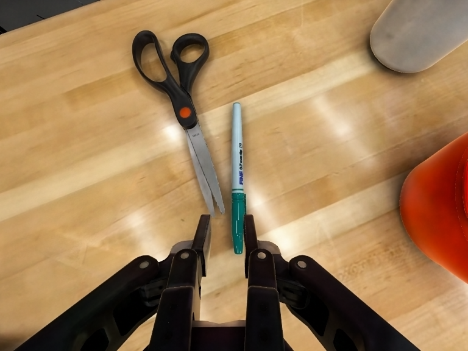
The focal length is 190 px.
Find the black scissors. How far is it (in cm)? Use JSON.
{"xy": [191, 116], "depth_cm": 18.1}
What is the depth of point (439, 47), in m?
0.163
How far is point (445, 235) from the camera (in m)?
0.125
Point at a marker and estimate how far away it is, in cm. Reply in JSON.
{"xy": [235, 147], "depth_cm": 18.0}
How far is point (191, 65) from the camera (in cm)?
19.4
